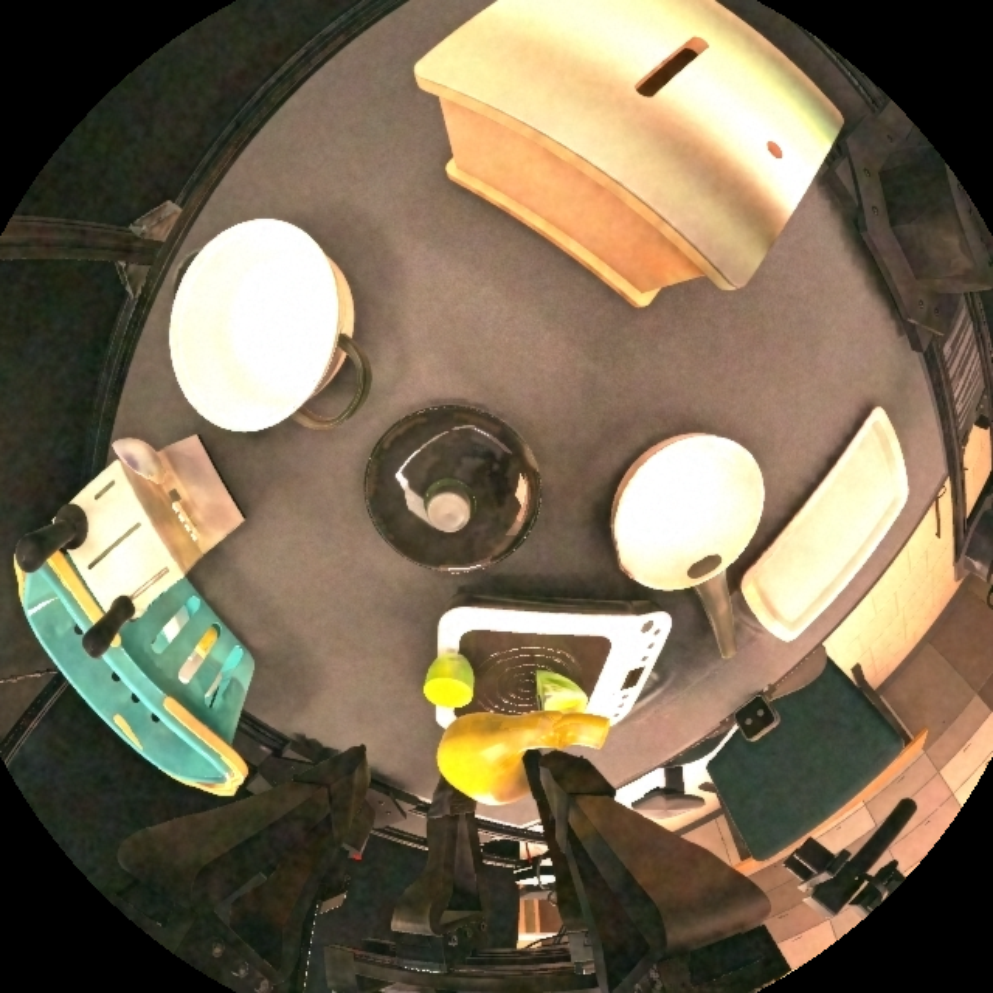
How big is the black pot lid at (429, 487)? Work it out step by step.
True span ≈ 11.1 cm
Edges: (365, 487), (541, 487)
Span in pixels = 541 - 365 = 176 px
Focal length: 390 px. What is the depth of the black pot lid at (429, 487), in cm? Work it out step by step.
Distance from the camera = focal length × true span / span in pixels = 390 × 11.1 / 176 = 24.6 cm
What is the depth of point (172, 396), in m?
0.220
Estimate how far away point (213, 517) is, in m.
0.219
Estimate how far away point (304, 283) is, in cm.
19.5
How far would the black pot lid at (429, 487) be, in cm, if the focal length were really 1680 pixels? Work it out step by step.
Distance from the camera = focal length × true span / span in pixels = 1680 × 11.1 / 176 = 106.0 cm
